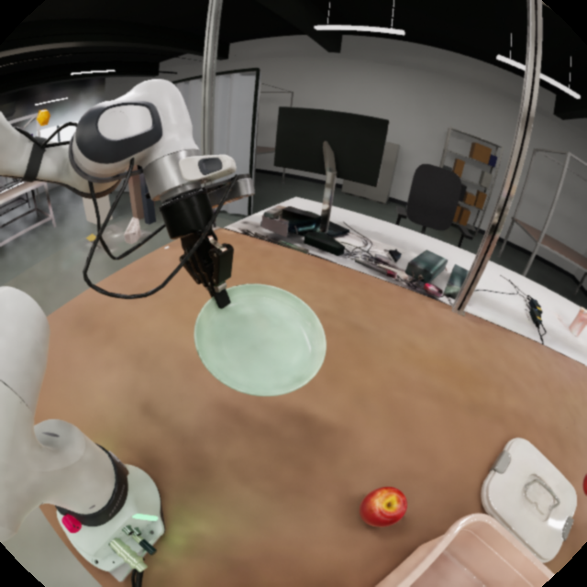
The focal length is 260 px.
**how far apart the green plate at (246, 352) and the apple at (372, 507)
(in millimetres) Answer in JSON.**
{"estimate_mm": 323}

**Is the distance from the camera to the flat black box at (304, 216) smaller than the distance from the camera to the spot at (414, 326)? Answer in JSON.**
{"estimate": false}

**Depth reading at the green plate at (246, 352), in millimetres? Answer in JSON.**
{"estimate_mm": 376}

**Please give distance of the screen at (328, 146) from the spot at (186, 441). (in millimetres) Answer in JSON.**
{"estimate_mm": 1186}

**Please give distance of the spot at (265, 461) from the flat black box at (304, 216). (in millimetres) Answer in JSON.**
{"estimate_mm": 1004}

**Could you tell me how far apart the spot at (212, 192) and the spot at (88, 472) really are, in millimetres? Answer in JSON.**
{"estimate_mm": 432}

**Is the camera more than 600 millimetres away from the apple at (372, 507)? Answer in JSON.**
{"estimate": false}

